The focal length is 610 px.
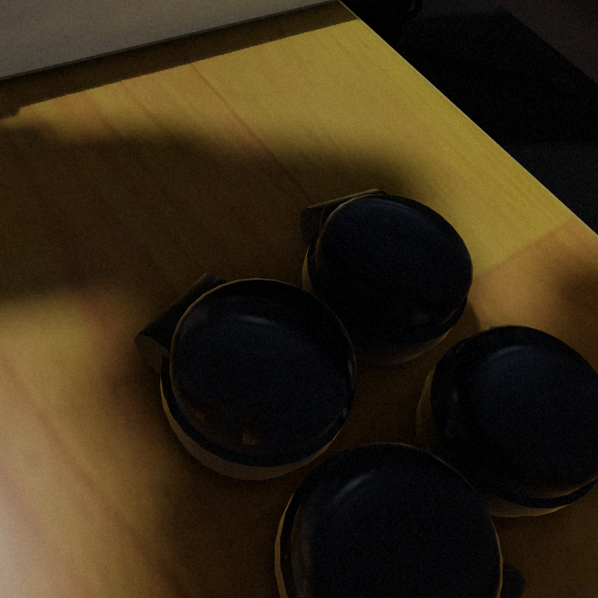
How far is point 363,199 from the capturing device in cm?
16.9

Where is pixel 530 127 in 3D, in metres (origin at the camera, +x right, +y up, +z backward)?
(0.238, 0.177, -0.628)

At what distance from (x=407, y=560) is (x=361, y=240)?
7.8cm

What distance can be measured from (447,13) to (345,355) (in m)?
0.70

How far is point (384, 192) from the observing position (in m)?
0.18

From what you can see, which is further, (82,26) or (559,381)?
(82,26)

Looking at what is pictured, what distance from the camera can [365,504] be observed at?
4.75 inches

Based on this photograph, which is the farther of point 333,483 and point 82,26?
point 82,26

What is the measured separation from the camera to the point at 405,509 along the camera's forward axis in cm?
12.1

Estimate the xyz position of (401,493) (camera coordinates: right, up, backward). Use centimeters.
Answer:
(2.1, -3.9, -12.3)

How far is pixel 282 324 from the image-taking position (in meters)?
0.14

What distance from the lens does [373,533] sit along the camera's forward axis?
0.386ft

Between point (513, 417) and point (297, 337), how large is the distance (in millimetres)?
52

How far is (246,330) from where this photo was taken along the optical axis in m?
0.14

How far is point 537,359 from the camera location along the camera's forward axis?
5.83 inches

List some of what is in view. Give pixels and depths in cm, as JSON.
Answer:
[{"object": "black caster wheel", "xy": [364, 258], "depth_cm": 15.6}]

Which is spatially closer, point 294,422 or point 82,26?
point 294,422
